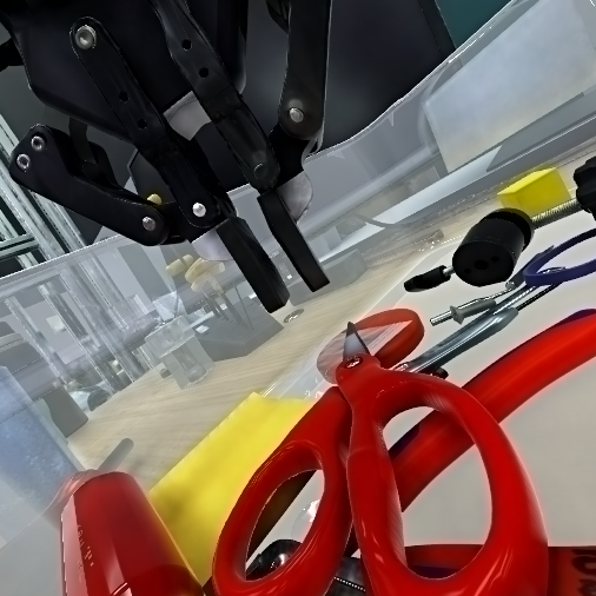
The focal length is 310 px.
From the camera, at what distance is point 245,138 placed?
10.0 centimetres

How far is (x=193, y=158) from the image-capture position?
0.111m

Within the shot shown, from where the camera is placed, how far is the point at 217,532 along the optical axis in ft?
0.320

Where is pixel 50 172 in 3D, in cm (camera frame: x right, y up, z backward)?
(-8.6, 4.3, -10.8)

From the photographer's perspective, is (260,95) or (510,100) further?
(260,95)

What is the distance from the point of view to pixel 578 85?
208 millimetres

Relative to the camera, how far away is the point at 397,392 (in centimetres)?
9.6

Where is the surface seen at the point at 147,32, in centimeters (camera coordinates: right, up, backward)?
(-4.7, 8.2, -9.8)

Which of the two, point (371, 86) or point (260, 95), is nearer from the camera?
point (371, 86)

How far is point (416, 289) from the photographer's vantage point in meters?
0.201

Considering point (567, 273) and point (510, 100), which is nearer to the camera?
point (567, 273)

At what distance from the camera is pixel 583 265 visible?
126 millimetres

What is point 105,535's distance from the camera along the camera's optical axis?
84 mm

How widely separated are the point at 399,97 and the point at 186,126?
35.9cm

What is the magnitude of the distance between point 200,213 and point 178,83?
40 millimetres

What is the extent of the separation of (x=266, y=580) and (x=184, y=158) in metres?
0.113

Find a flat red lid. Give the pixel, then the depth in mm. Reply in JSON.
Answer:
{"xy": [401, 343], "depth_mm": 147}

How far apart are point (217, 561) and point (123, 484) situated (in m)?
0.065
